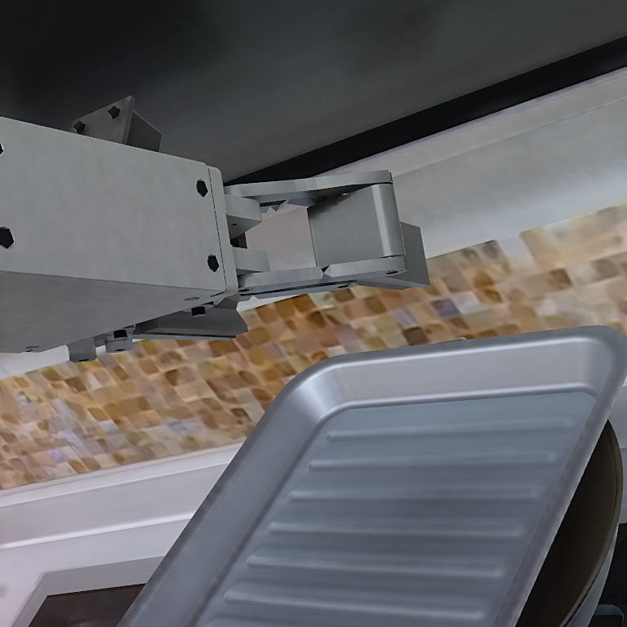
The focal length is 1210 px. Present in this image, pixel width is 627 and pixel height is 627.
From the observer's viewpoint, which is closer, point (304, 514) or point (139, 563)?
point (304, 514)

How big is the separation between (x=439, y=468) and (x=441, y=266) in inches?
8.77

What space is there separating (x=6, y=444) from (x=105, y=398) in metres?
0.179

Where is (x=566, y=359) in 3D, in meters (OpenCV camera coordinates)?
(0.162, 0.030, 0.776)

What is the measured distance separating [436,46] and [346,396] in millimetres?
308

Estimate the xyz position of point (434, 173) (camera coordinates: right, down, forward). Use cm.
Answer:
(9.1, -10.5, 90.4)

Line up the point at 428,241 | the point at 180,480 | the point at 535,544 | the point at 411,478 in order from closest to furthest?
the point at 535,544 < the point at 411,478 < the point at 428,241 < the point at 180,480

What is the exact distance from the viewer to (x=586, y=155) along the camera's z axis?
85.1 centimetres

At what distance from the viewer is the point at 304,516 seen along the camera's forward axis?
0.822 m

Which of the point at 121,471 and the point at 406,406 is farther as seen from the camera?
the point at 121,471

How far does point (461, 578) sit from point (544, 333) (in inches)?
7.17

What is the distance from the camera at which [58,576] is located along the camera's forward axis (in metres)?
1.294

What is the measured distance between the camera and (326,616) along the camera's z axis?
72.7cm

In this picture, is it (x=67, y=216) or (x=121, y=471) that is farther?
(x=121, y=471)

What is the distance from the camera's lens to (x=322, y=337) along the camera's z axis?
105.3 centimetres

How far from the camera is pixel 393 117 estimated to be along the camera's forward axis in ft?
2.576

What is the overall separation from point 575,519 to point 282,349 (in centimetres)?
36.9

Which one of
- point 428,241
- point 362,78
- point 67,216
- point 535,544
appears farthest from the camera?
point 428,241

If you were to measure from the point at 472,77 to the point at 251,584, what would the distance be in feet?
1.164

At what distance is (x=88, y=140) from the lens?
1.057 ft

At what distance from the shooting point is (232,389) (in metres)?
1.136

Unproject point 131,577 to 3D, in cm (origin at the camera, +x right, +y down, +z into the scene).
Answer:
(-18.1, 26.4, 120.5)

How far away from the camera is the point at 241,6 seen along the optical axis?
62.2 centimetres
